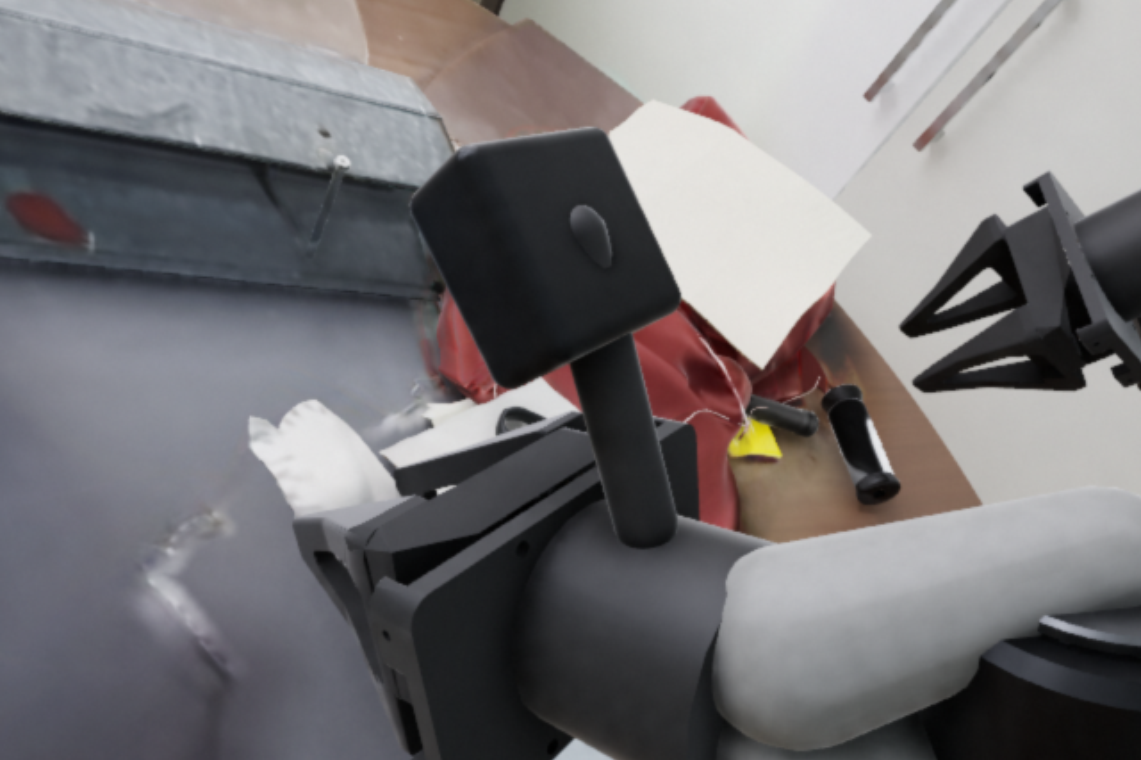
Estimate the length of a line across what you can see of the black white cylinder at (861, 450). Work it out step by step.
Physical span: about 8.6 cm
Opposite edges: (835, 387), (883, 502)
Span in pixels = sqrt((883 - 835)^2 + (502 - 387)^2) = 125 px
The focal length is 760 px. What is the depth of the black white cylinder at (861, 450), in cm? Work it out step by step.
Depth = focal length * physical span / span in pixels = 760 * 8.6 / 125 = 52.3 cm
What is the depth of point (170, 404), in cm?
30.9
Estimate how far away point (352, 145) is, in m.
0.363
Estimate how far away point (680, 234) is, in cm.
46.2
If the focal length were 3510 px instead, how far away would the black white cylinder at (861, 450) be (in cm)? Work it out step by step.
Depth = focal length * physical span / span in pixels = 3510 * 8.6 / 125 = 241.5 cm
